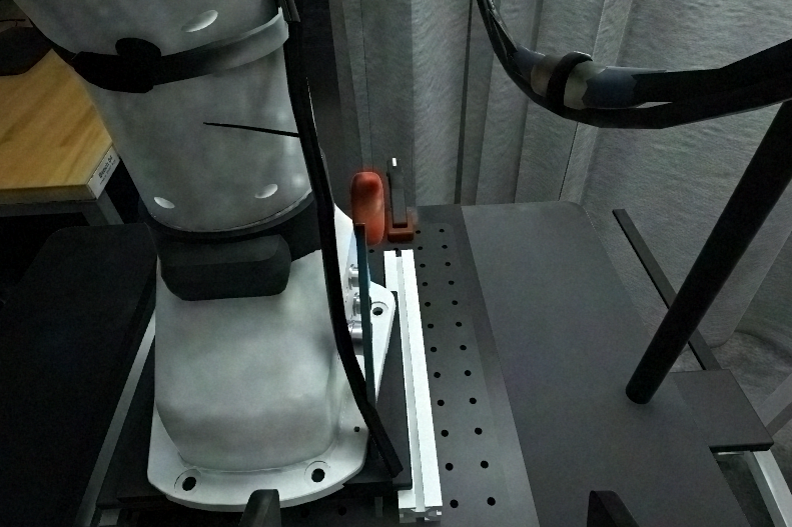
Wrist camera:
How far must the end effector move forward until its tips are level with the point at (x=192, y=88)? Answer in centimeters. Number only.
8.9
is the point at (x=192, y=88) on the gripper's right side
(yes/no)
No
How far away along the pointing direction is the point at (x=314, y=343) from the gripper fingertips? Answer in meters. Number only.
0.145
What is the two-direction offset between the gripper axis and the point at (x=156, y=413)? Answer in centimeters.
left by 17.2; down by 7.8
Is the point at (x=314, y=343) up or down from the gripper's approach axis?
down
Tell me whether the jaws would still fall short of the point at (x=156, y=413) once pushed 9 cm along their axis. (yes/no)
Yes
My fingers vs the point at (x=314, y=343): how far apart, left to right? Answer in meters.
left by 0.057
